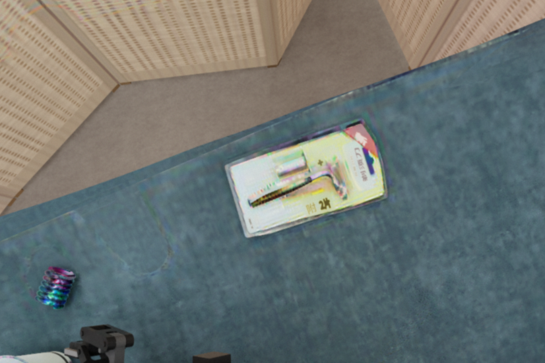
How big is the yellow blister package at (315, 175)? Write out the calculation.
Physical size ≈ 19.8 cm
Edge pixels: (234, 201), (380, 155)
Apparent size = √((380 − 234)² + (201 − 155)²) = 153 px
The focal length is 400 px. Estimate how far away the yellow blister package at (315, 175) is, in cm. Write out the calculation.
Distance = focal length × physical size / apparent size = 400 × 19.8 / 153 = 51.8 cm
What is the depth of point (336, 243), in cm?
51.8
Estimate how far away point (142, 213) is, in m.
0.525
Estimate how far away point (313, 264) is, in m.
0.516
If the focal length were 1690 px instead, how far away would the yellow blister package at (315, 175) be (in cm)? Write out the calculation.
Distance = focal length × physical size / apparent size = 1690 × 19.8 / 153 = 218.7 cm
